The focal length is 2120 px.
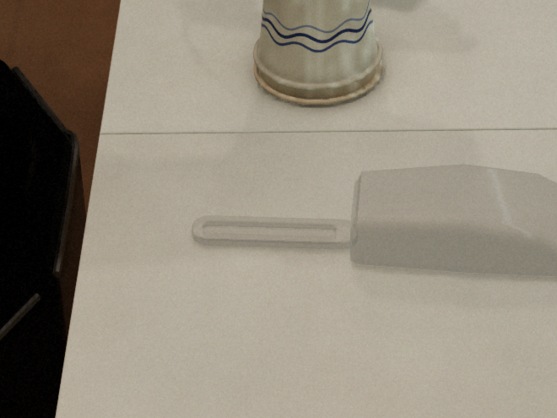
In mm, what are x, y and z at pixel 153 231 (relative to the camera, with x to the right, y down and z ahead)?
(-70, 13, 1178)

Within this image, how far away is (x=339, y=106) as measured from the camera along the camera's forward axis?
4.165ft

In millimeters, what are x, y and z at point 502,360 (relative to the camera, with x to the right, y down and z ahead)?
(114, 77, 1085)

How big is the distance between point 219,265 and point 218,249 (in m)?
0.01

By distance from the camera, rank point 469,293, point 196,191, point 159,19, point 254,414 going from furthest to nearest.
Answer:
point 159,19 → point 196,191 → point 469,293 → point 254,414

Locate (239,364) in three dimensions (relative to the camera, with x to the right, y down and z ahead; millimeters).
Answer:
(-20, 80, 1088)

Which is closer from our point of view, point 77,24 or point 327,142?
point 327,142

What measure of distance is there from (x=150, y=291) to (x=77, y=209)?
0.89m

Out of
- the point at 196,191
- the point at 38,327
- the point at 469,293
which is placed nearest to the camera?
the point at 469,293

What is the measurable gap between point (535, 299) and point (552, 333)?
0.03 meters

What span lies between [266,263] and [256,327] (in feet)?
0.17

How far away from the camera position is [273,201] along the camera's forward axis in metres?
1.20

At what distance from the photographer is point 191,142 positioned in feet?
4.08

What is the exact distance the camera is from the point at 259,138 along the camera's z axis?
124.6cm

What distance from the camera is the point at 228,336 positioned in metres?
1.11

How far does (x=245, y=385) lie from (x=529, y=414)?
14.4cm

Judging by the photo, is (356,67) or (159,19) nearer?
(356,67)

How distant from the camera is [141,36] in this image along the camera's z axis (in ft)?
4.39

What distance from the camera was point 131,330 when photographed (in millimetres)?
1112

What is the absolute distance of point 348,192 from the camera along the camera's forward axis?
47.32 inches

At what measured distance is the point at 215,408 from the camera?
1.06 m

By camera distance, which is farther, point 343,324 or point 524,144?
point 524,144

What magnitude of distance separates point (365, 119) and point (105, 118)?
155 mm
